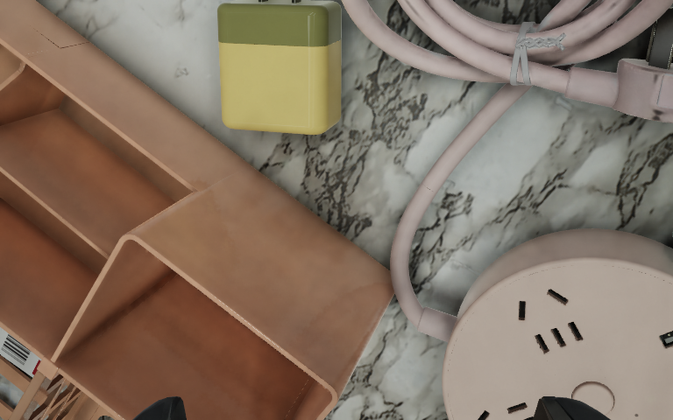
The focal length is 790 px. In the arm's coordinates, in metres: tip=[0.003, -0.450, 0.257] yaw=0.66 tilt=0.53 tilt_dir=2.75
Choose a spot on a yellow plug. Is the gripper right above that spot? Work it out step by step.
Yellow plug: at (264, 42)
Where the gripper would land: (490, 128)
Error right in the picture ≈ -0.078 m
Error up in the picture ≈ 0.031 m
Picture right, in the arm's axes = (cos(yaw), sin(yaw)) = (cos(0.66), sin(0.66)) = (0.790, 0.613)
Picture up, in the arm's axes = (-sin(yaw), cos(yaw)) = (-0.613, 0.790)
Move = error right · picture right + error up · picture up = -0.078 · (0.790, 0.613) + 0.031 · (-0.613, 0.790) = (-0.081, -0.023) m
Goal = tip + move = (0.003, -0.450) + (-0.081, -0.023) = (-0.078, -0.473) m
Distance to move = √((-0.081)² + (-0.023)²) = 0.084 m
Lined up (within 0.02 m)? 0.084 ≥ 0.02, so no
